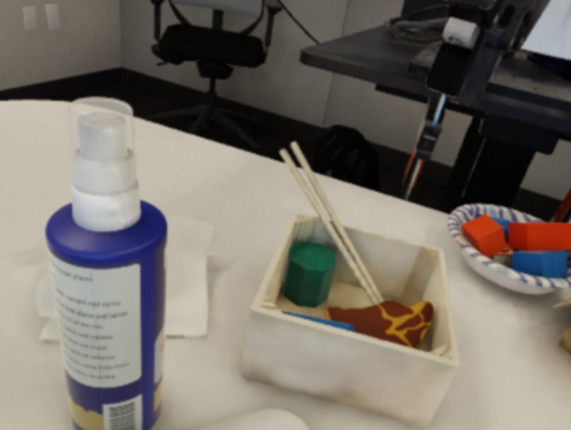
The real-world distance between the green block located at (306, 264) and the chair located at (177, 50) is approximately 74.7in.
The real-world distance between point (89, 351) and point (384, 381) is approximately 6.9in.
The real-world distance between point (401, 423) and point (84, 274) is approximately 8.9in.
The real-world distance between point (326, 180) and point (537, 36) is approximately 13.6in.
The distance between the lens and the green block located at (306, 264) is 14.1in.
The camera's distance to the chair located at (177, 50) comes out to 79.5in.
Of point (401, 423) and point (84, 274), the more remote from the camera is point (401, 423).
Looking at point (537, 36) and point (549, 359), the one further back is point (537, 36).
